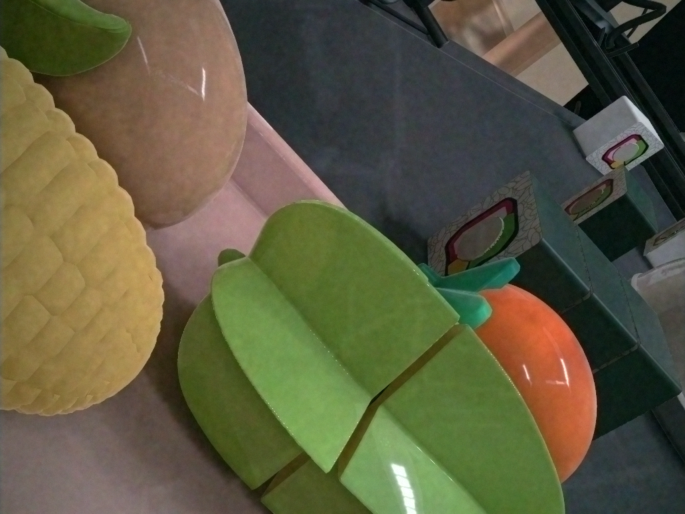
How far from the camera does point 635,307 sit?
0.912ft

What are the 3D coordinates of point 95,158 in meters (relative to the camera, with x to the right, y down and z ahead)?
(-0.027, -0.011, 0.105)

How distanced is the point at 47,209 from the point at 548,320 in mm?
124

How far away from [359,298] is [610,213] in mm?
261

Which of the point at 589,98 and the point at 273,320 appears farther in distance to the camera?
the point at 589,98

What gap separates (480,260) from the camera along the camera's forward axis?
0.840 feet

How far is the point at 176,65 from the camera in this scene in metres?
0.13

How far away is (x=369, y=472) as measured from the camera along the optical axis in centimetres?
13.9

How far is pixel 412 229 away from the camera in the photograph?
283mm

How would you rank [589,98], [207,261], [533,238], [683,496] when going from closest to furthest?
[207,261] → [533,238] → [683,496] → [589,98]

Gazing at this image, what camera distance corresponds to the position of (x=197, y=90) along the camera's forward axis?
13.5 cm

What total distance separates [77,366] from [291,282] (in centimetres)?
5.0

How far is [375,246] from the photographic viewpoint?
140mm

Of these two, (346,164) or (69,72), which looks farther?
(346,164)

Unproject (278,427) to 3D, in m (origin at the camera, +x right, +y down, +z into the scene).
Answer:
(-0.010, 0.027, 0.150)

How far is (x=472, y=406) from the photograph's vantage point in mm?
146
